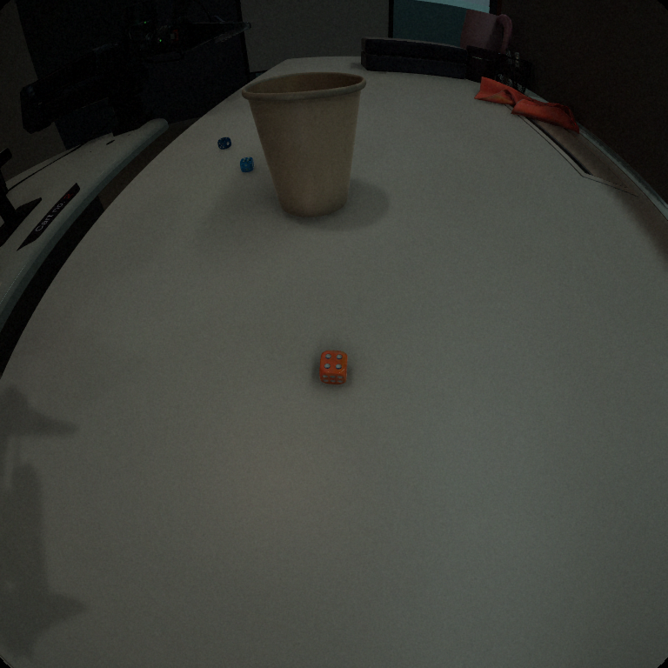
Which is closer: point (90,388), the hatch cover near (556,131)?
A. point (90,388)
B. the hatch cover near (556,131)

A.

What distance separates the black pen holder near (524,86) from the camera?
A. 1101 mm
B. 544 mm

B.

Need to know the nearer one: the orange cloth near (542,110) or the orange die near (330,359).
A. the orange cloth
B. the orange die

B.

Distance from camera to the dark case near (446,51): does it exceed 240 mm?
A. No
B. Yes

B.

